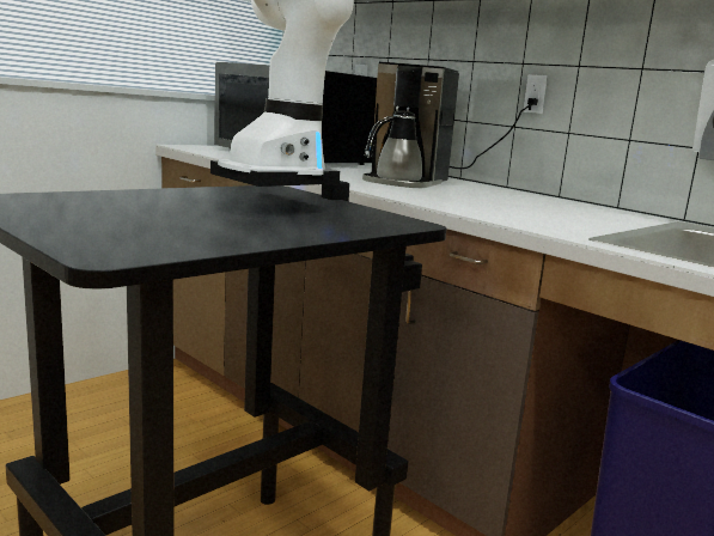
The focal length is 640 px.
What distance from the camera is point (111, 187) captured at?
2494mm

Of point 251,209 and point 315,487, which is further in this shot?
point 315,487

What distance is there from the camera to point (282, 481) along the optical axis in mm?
1988

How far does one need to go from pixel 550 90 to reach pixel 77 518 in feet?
5.57

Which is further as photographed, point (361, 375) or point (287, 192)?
point (361, 375)

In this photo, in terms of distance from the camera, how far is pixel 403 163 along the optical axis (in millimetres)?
1934

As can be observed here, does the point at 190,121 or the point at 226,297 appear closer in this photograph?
the point at 226,297

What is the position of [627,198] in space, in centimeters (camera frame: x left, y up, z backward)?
(-80.5, 20.9, -184.9)

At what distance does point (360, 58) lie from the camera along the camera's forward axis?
101.70 inches

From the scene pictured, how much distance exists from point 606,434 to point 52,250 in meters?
1.08

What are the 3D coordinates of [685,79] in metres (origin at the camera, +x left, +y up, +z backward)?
(-0.900, 0.517, -1.690)

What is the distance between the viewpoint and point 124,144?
248.9cm

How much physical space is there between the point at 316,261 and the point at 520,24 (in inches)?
39.50

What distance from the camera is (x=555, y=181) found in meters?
2.02

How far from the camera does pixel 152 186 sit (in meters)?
2.60

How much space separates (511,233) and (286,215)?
0.50 meters

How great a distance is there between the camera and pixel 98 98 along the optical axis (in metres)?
2.39
